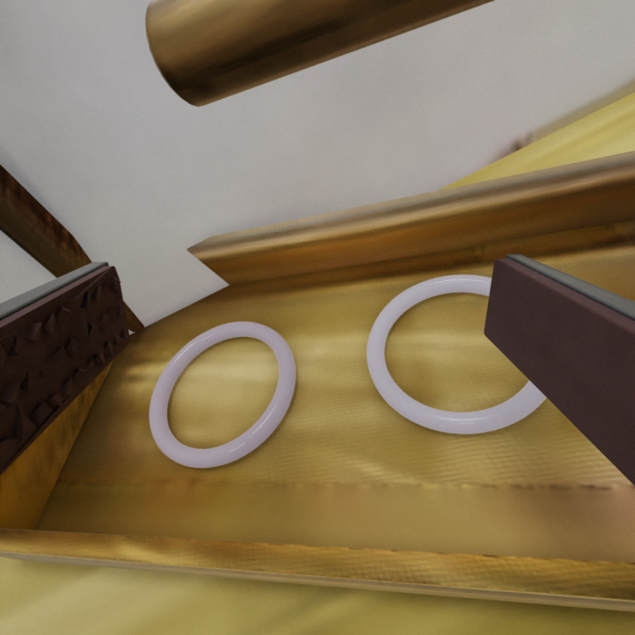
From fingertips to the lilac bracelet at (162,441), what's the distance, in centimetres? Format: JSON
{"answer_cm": 11.5}

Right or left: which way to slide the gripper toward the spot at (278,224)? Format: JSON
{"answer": "left"}

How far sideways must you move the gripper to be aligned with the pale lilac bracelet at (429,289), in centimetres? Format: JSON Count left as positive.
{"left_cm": -5.3}

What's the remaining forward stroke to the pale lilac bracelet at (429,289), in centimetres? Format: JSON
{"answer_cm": 7.8}

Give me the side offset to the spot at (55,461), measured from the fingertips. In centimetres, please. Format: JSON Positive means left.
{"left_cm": 11.9}

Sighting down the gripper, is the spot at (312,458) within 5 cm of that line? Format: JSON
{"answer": false}

